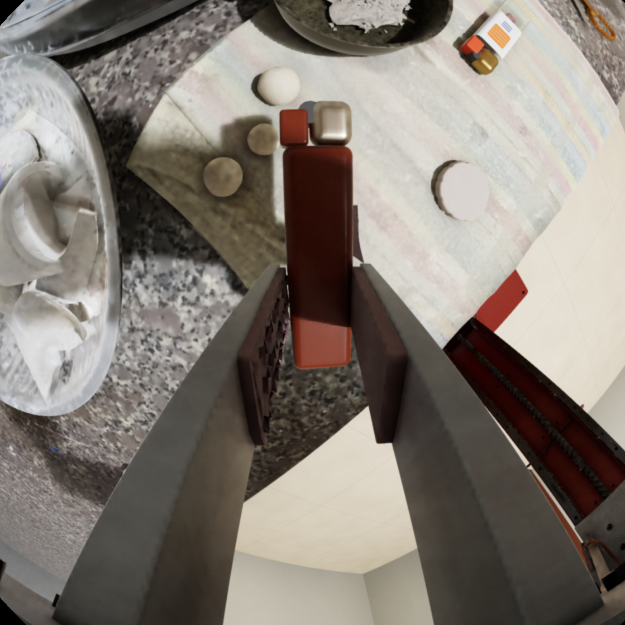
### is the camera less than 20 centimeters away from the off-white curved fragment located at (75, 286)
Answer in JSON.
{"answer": true}

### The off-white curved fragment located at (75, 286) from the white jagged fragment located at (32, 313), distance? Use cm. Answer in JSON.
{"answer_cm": 2.5}

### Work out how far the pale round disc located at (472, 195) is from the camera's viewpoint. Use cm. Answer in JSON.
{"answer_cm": 12.6}

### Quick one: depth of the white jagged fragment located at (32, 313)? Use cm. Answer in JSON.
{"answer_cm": 9.1}

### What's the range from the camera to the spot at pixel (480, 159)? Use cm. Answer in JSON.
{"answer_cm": 12.3}

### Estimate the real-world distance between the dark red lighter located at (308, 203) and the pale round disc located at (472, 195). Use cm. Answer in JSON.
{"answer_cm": 9.8}

